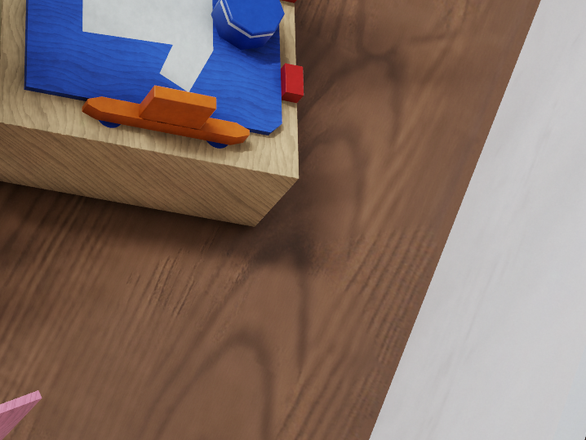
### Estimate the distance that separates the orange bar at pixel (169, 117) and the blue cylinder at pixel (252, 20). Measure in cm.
10 cm

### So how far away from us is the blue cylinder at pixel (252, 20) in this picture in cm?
189 cm

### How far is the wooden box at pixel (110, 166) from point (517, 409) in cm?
39 cm

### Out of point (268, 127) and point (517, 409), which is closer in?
point (517, 409)

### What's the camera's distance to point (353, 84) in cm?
204 cm

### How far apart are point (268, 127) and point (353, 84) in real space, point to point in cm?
17 cm

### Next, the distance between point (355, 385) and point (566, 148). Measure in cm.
24 cm

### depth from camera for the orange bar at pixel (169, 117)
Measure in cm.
183 cm

